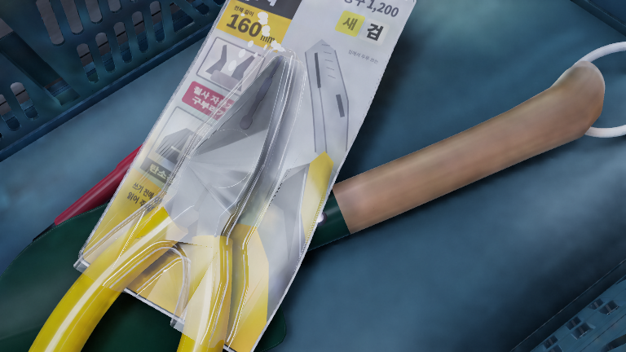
more distant: the surface at 130,6 or the yellow handled pliers at 278,95: surface at 130,6
the hand trowel at 522,125-to-surface at 88,30 depth gap (metres): 0.04
the surface at 394,250 depth (from camera) (metres): 0.15
the surface at 617,180 z-depth (metres): 0.15
line length the yellow handled pliers at 278,95 to the hand trowel at 522,125 (metres): 0.08
the surface at 579,212 distance from lens (metres): 0.15
closest between the surface at 391,94 and the surface at 394,286: surface at 394,286
the surface at 130,6 → the surface at 394,250 length (metres): 0.14
